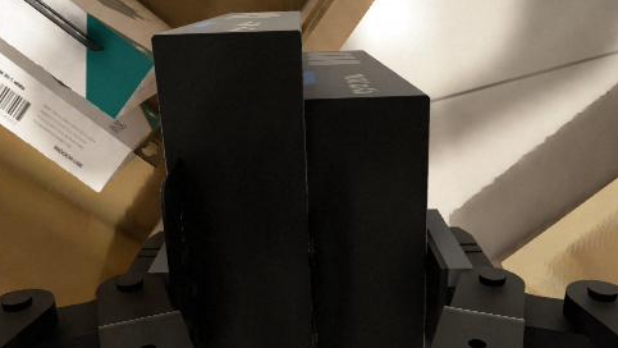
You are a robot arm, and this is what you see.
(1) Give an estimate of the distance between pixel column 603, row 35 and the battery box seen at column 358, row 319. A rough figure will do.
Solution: 42 cm
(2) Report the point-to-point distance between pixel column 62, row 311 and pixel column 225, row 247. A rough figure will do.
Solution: 3 cm
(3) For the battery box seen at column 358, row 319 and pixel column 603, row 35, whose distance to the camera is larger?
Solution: pixel column 603, row 35
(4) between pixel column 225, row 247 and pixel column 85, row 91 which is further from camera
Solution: pixel column 85, row 91
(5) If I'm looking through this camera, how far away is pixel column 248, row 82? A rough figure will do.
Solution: 12 cm
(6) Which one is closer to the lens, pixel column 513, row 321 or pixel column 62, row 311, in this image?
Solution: pixel column 513, row 321
